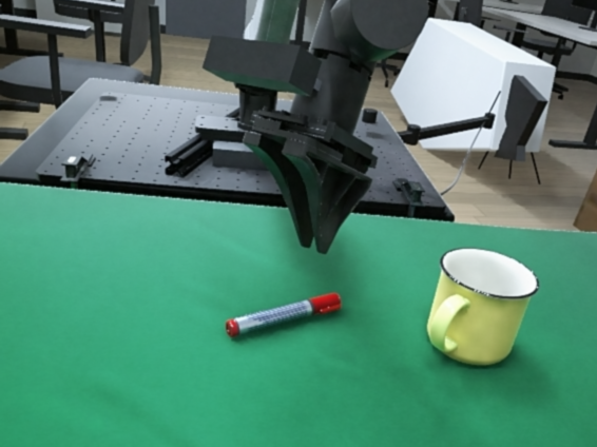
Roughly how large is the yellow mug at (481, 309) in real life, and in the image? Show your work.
Real size ≈ 12.0 cm
Edges: (471, 364), (493, 252)
Size in pixels = sqrt((493 - 471)^2 + (364 - 252)^2) = 114 px
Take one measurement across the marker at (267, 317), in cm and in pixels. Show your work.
Real size ≈ 9.3 cm
Edges: (225, 329), (313, 305)
Size in pixels = sqrt((313 - 225)^2 + (329 - 305)^2) = 91 px
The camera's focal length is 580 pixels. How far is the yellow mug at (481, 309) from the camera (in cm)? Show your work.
Distance = focal length * real size / size in pixels = 580 * 12.0 / 114 = 61.1 cm
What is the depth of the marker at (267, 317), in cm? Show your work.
Distance = focal length * real size / size in pixels = 580 * 9.3 / 91 = 59.3 cm
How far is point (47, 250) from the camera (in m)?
0.648
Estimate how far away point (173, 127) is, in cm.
108.5
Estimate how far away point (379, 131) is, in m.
1.260
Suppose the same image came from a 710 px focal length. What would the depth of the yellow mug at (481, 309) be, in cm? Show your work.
Distance = focal length * real size / size in pixels = 710 * 12.0 / 114 = 74.7 cm
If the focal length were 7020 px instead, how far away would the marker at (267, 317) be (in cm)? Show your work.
Distance = focal length * real size / size in pixels = 7020 * 9.3 / 91 = 717.4 cm
